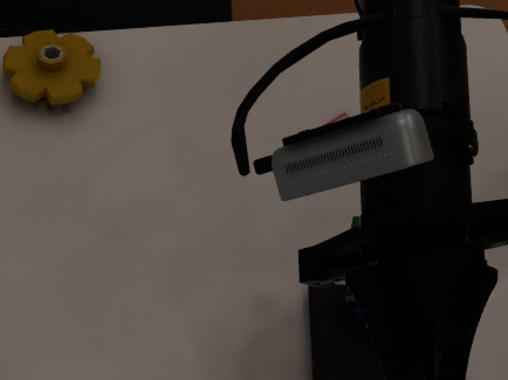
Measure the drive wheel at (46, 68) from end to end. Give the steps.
Real size: about 8.6 cm
Endpoints: (3, 65), (100, 72)
Apparent size = sqrt((100 - 3)^2 + (72 - 65)^2) = 97 px
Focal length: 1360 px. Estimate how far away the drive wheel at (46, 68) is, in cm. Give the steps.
Distance from the camera = focal length * real size / apparent size = 1360 * 8.6 / 97 = 120.6 cm
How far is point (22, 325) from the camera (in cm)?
107.3
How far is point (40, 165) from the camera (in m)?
1.176
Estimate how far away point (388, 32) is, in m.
0.702
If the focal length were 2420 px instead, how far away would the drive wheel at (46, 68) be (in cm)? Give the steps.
Distance from the camera = focal length * real size / apparent size = 2420 * 8.6 / 97 = 214.6 cm
